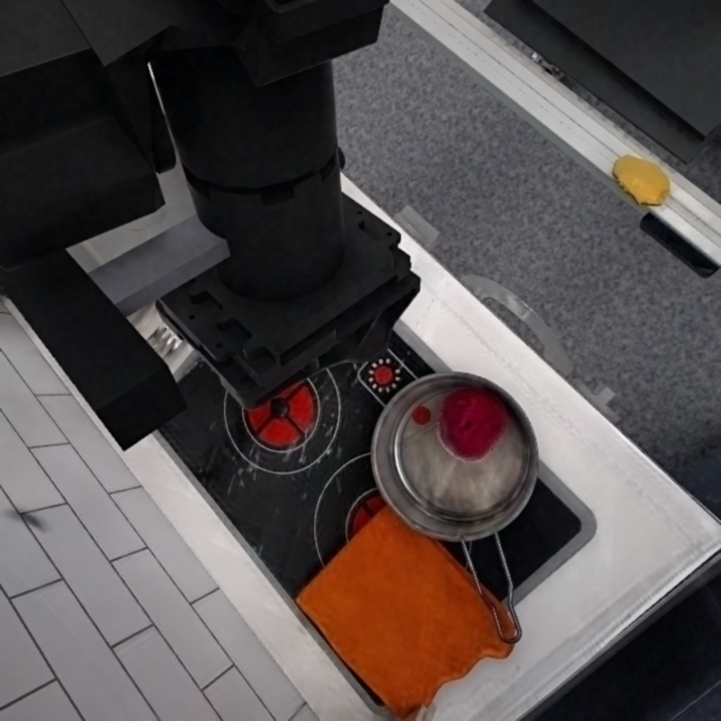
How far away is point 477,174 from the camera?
1.04 metres

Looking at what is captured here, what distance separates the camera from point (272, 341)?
9.28 inches

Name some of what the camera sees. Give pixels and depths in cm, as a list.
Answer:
- red toy food (471, 417): 34.6 cm
- silver metal pan (452, 497): 38.9 cm

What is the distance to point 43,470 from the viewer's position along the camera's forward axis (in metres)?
0.41

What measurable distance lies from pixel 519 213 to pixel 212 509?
761 mm

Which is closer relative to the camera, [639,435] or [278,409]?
[278,409]

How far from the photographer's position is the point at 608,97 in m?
0.37

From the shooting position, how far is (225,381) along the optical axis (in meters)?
0.25

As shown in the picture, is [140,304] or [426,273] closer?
[140,304]

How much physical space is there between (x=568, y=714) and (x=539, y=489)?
30.4cm

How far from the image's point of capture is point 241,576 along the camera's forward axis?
0.44m

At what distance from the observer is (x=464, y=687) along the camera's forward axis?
388 millimetres

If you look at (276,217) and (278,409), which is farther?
(278,409)

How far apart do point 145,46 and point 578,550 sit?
34.0 cm

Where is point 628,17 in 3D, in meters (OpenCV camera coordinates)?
(0.155, -0.199, 0.357)

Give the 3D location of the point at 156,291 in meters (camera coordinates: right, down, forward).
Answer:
(-0.072, -0.024, 0.217)

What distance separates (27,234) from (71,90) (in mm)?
41

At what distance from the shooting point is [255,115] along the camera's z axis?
182 mm
